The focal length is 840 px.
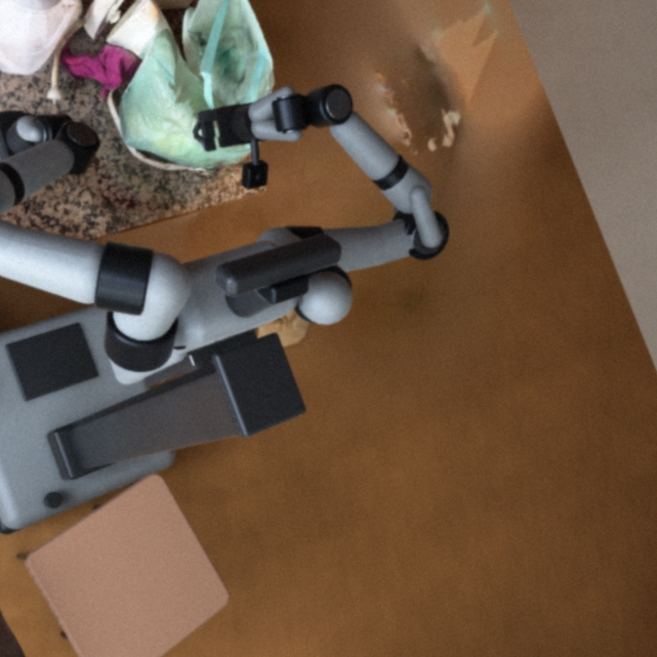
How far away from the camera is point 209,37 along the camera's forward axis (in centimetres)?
161.2

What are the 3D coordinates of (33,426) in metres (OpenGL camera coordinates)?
(-0.727, -0.243, -2.027)

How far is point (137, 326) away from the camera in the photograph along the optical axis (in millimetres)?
1067

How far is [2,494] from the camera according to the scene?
77.41 inches

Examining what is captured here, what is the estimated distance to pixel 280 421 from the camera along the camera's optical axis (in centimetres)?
122.3

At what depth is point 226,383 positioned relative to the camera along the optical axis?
3.914 ft

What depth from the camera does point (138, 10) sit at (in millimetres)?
1615

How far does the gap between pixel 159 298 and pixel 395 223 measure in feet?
1.854

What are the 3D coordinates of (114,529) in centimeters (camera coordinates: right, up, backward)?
(-47.1, -44.2, -182.4)

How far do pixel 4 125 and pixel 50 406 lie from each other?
902mm

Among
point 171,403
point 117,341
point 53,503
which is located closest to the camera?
point 117,341

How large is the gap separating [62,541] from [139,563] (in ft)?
0.597

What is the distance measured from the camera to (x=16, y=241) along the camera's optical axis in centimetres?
100.8

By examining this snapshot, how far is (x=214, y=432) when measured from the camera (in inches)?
50.44

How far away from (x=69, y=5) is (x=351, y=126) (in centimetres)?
59.1

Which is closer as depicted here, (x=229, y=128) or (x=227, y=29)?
(x=229, y=128)

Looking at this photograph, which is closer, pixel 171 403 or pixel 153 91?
pixel 171 403

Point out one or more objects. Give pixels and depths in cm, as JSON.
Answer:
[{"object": "magenta cloth", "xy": [101, 66], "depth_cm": 164.3}, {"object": "white plastic bag", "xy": [38, 5], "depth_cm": 143.2}, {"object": "pinkish-beige square slab", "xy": [119, 599], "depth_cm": 179.8}]
